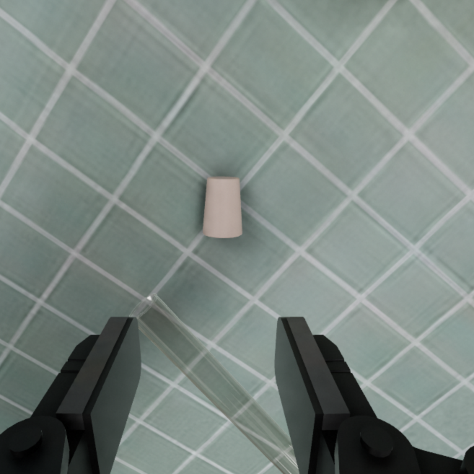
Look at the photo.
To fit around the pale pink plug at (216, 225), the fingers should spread 1.7 cm.
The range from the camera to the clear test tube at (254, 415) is 20.3 cm.
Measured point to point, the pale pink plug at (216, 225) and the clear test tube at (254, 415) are 11.9 cm apart.
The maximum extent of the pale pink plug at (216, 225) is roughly 2.8 cm.
